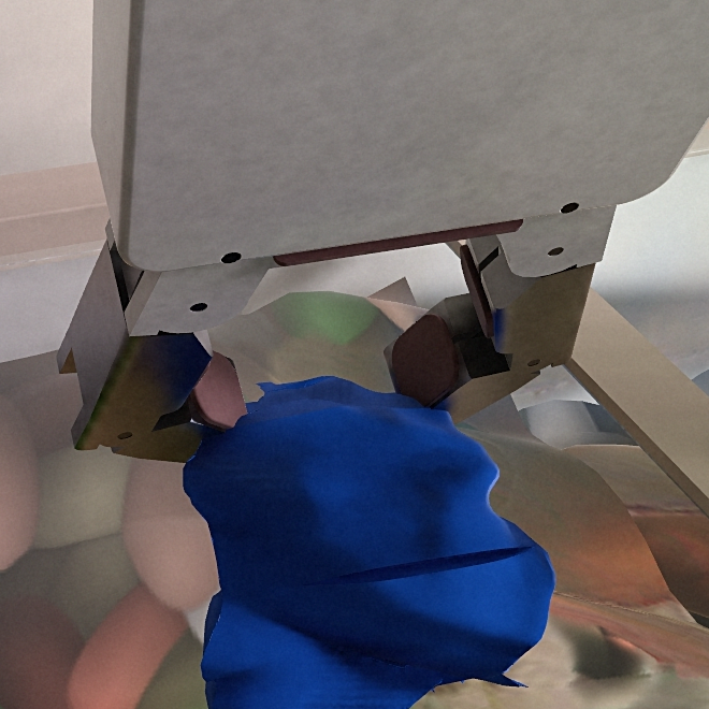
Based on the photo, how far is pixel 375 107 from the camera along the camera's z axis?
0.312 meters

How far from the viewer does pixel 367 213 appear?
0.354 meters

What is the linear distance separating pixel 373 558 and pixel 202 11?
22.5 cm

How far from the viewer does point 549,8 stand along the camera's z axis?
29.6 cm

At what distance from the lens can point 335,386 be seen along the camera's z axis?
0.518 meters

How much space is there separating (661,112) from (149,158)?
0.131 m

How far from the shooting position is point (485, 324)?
17.87 inches

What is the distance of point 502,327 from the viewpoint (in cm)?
44.8

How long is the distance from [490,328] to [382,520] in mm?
72

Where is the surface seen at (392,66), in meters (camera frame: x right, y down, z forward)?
(0.008, -0.063, 0.300)

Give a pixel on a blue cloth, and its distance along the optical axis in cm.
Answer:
(370,558), 44.5 cm

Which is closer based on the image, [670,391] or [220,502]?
[220,502]

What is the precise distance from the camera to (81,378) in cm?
43.2

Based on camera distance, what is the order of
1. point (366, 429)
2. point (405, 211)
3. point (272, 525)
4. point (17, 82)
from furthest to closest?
point (17, 82)
point (366, 429)
point (272, 525)
point (405, 211)

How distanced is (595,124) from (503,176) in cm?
2.7

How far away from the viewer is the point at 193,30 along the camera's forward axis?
0.888ft

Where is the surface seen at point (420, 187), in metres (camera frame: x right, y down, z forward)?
(0.017, -0.042, 0.349)

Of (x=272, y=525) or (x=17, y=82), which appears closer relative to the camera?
(x=272, y=525)
